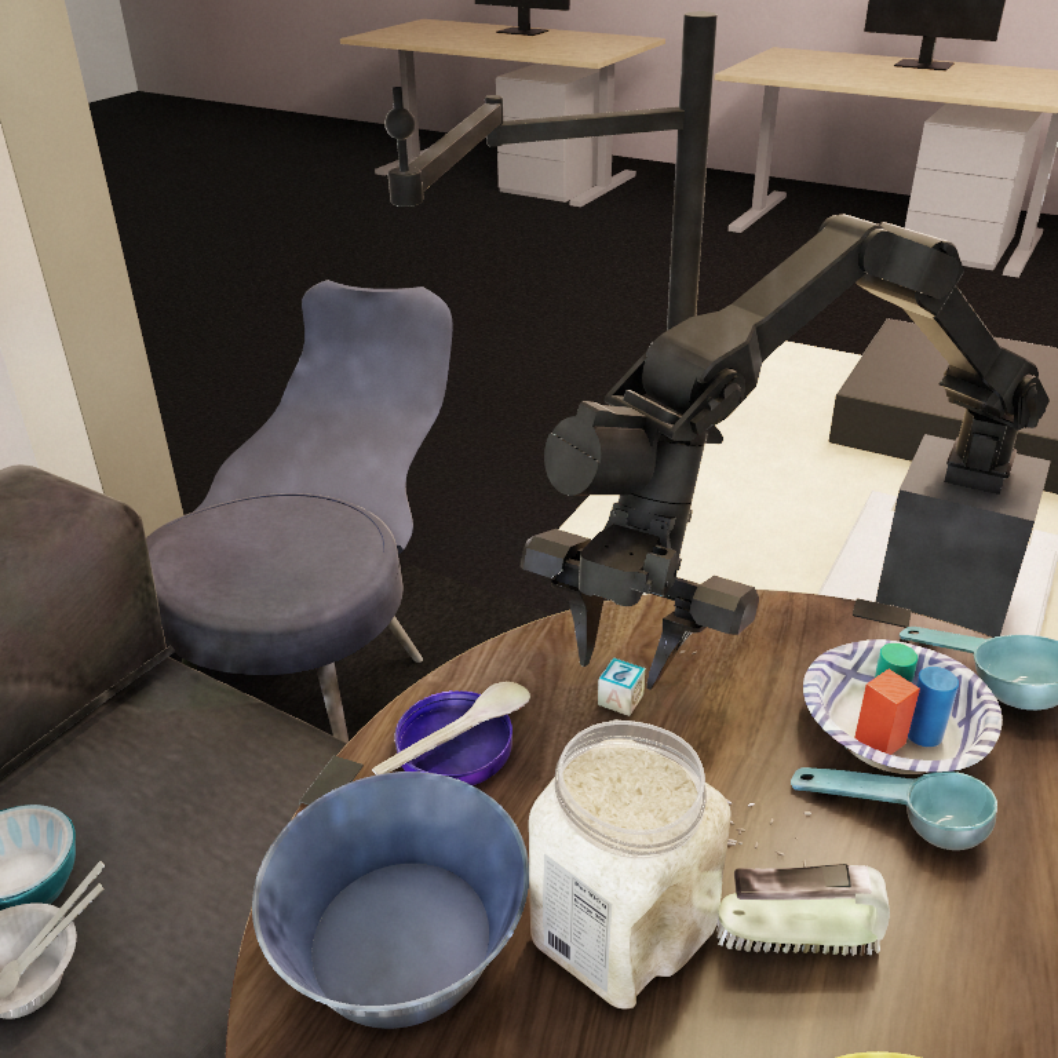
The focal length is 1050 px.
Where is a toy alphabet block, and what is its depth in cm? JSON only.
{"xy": [621, 696], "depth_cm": 86.1}
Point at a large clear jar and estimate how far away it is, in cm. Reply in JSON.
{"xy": [627, 858], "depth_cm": 59.7}
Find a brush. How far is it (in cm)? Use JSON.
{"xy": [838, 909], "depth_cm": 68.5}
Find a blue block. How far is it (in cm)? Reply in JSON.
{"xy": [936, 688], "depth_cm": 80.0}
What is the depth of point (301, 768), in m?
1.668
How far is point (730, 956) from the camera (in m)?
0.686
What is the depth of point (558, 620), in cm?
97.5
